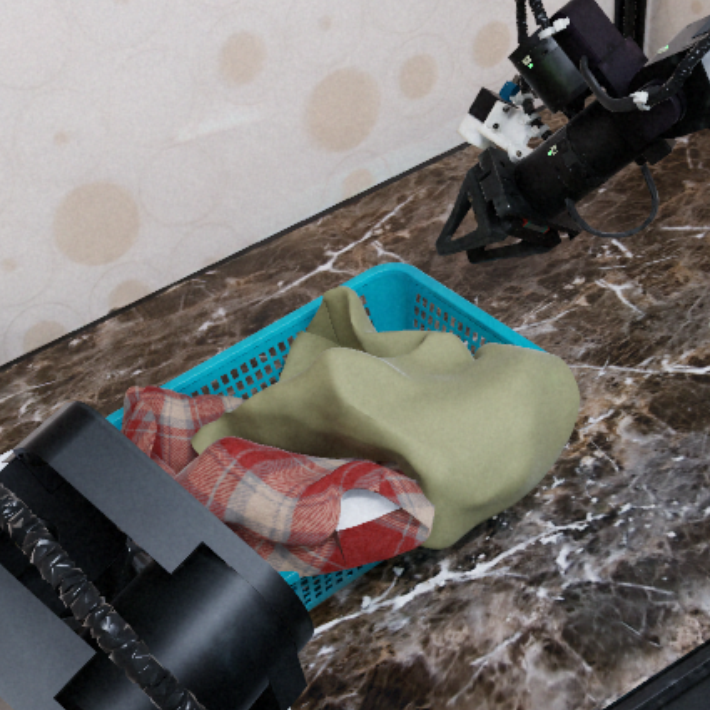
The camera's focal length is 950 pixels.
The camera sees the olive green cloth at pixel <476, 413> at a depth of 69.7 centimetres.
Given the spot at <151, 27> and the spot at <518, 134>, the farther one from the lens is the spot at <151, 27>.
Between the spot at <126, 491> and the spot at <610, 502>, the object deeper in the scene is the spot at <610, 502>.
Looking through the camera, the spot at <401, 645> is about 74.1 centimetres away.
The camera's distance to the spot at <440, 299> comes out to 89.4 centimetres.
The camera's distance to the spot at <263, 401> comes out to 75.1 centimetres.
distance from the olive green cloth at pixel <476, 413> to the spot at <126, 491> is roughly 41.2 centimetres
Straight-line distance, the spot at <440, 299> to the spot at <263, 401>: 22.7 centimetres.
